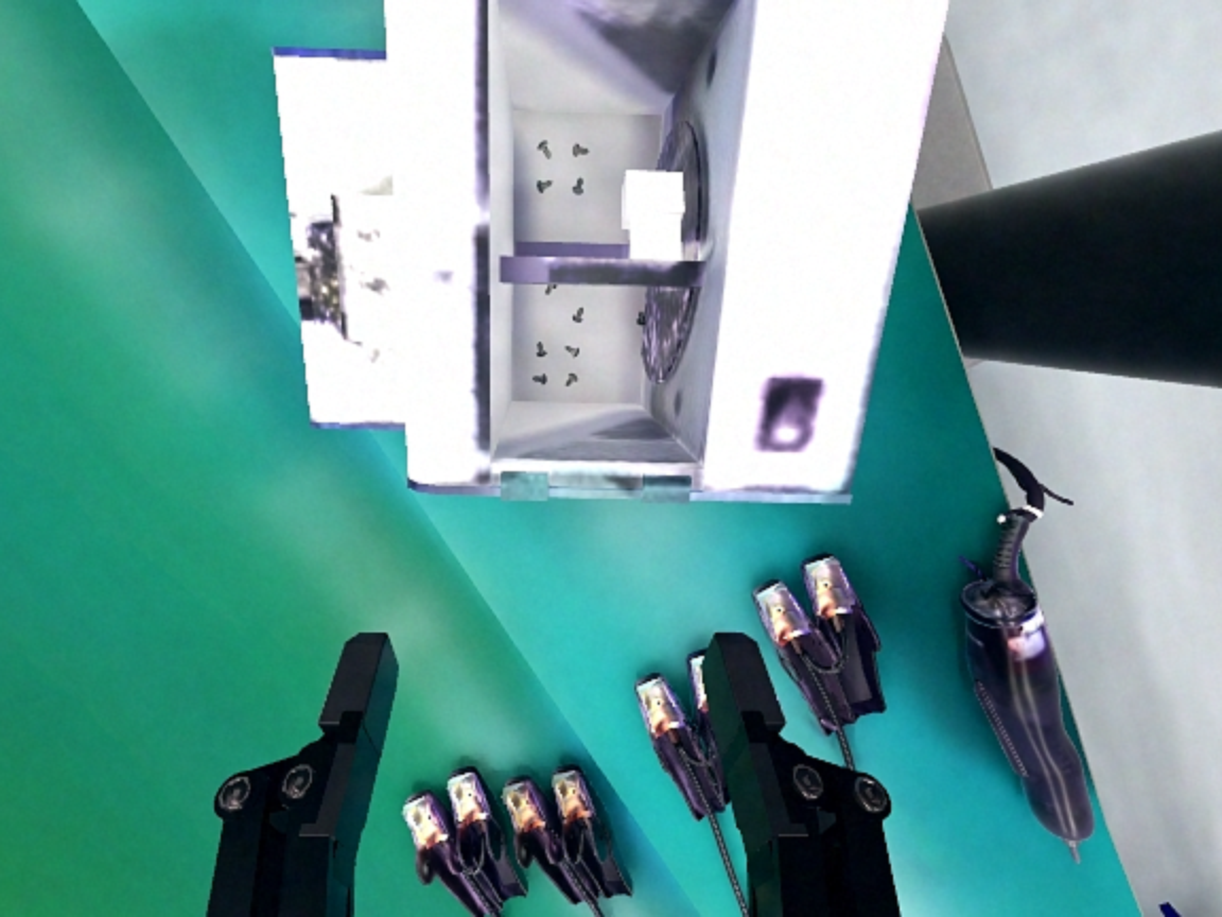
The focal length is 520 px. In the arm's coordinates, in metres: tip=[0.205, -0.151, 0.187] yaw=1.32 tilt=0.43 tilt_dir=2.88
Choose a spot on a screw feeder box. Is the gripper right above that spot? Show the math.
Screw feeder box: pixel (743, 245)
Where the gripper would land: (545, 443)
Error right in the picture ≈ 0.044 m
Error up in the picture ≈ 0.087 m
Picture right, in the arm's axes = (cos(yaw), sin(yaw)) = (cos(1.32), sin(1.32)) = (0.248, 0.969)
Picture up, in the arm's axes = (-sin(yaw), cos(yaw)) = (-0.969, 0.248)
Move = error right * picture right + error up * picture up = 0.044 * (0.248, 0.969) + 0.087 * (-0.969, 0.248) = (-0.073, 0.064) m
Target = tip + move = (0.205, -0.151) + (-0.073, 0.064) = (0.132, -0.087) m
Distance to move = sqrt((-0.073)^2 + 0.064^2) = 0.097 m
Lined up (within 0.02 m)? 0.097 >= 0.02, so no
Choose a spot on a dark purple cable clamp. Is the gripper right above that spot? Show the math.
Dark purple cable clamp: pixel (442, 839)
Where the gripper would land: (545, 443)
Error right in the picture ≈ -0.072 m
Error up in the picture ≈ -0.282 m
Picture right, in the arm's axes = (cos(yaw), sin(yaw)) = (cos(1.32), sin(1.32)) = (0.248, 0.969)
Picture up, in the arm's axes = (-sin(yaw), cos(yaw)) = (-0.969, 0.248)
Move = error right * picture right + error up * picture up = -0.072 * (0.248, 0.969) + (-0.282) * (-0.969, 0.248) = (0.255, -0.140) m
Target = tip + move = (0.205, -0.151) + (0.255, -0.140) = (0.460, -0.291) m
Distance to move = sqrt(0.255^2 + (-0.140)^2) = 0.291 m
Lined up (within 0.02 m)? 0.291 >= 0.02, so no
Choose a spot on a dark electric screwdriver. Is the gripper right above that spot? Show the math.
Dark electric screwdriver: pixel (1038, 731)
Where the gripper would land: (545, 443)
Error right in the picture ≈ 0.292 m
Error up in the picture ≈ -0.169 m
Picture right, in the arm's axes = (cos(yaw), sin(yaw)) = (cos(1.32), sin(1.32)) = (0.248, 0.969)
Picture up, in the arm's axes = (-sin(yaw), cos(yaw)) = (-0.969, 0.248)
Move = error right * picture right + error up * picture up = 0.292 * (0.248, 0.969) + (-0.169) * (-0.969, 0.248) = (0.236, 0.241) m
Target = tip + move = (0.205, -0.151) + (0.236, 0.241) = (0.441, 0.090) m
Distance to move = sqrt(0.236^2 + 0.241^2) = 0.337 m
Lined up (within 0.02 m)? 0.337 >= 0.02, so no
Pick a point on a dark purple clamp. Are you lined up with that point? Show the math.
Dark purple clamp: pixel (843, 693)
Where the gripper would land: (545, 443)
Error right in the picture ≈ 0.182 m
Error up in the picture ≈ -0.154 m
Picture right, in the arm's axes = (cos(yaw), sin(yaw)) = (cos(1.32), sin(1.32)) = (0.248, 0.969)
Picture up, in the arm's axes = (-sin(yaw), cos(yaw)) = (-0.969, 0.248)
Move = error right * picture right + error up * picture up = 0.182 * (0.248, 0.969) + (-0.154) * (-0.969, 0.248) = (0.194, 0.138) m
Target = tip + move = (0.205, -0.151) + (0.194, 0.138) = (0.399, -0.013) m
Distance to move = sqrt(0.194^2 + 0.138^2) = 0.238 m
Lined up (within 0.02 m)? 0.238 >= 0.02, so no
